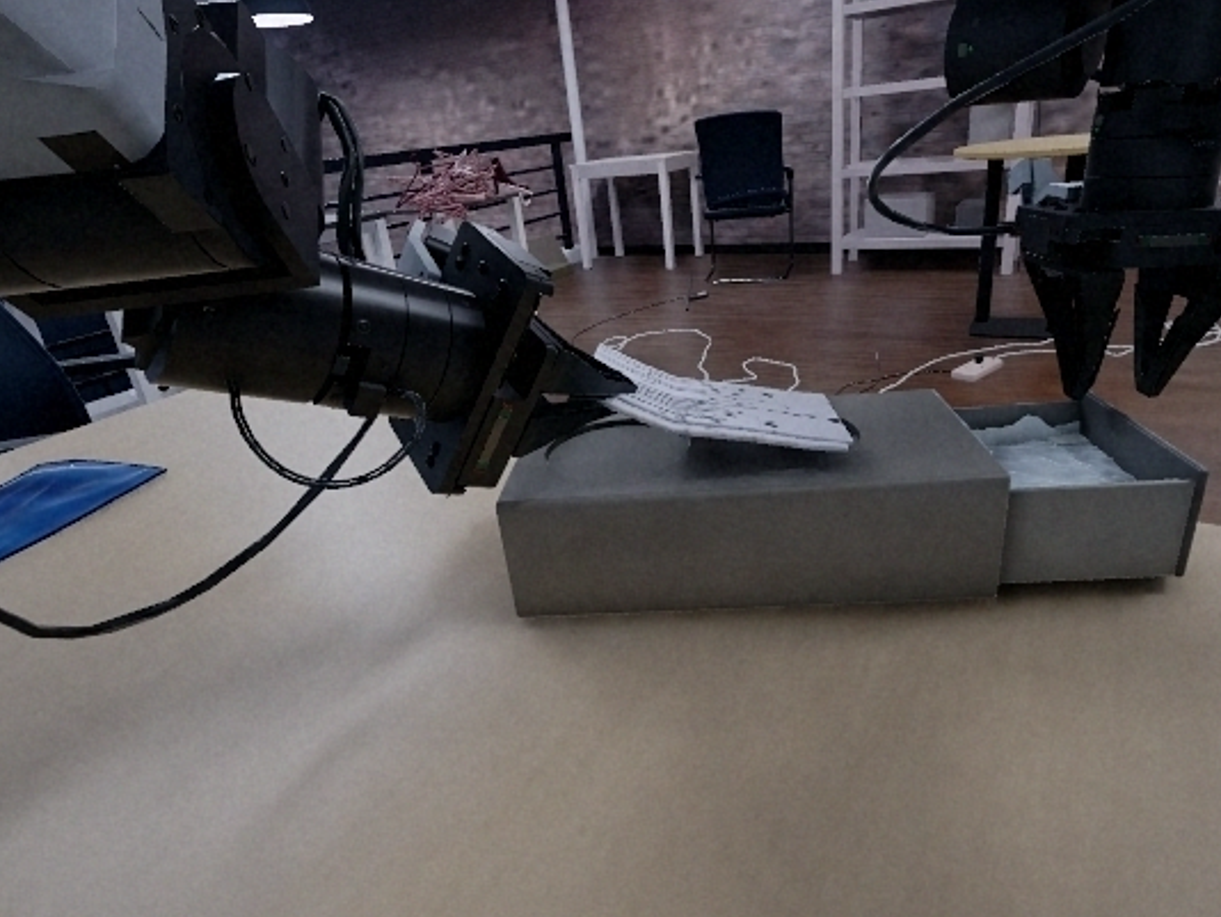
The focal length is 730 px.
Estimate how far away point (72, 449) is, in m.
0.701
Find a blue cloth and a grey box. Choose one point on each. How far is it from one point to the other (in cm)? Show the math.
Blue cloth: pixel (90, 490), depth ≈ 58.9 cm
Grey box: pixel (787, 531), depth ≈ 35.3 cm
Offset in the image plane ≈ 51.2 cm
Depth offset = 58.9 - 35.3 = 23.6 cm
Total distance = sqrt(offset in the image plane^2 + depth offset^2) = sqrt(51.2^2 + 23.6^2) = 56.4 cm
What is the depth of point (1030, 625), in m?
0.345
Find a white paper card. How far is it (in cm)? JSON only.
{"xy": [657, 403], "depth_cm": 36.9}
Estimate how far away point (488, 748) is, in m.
0.308
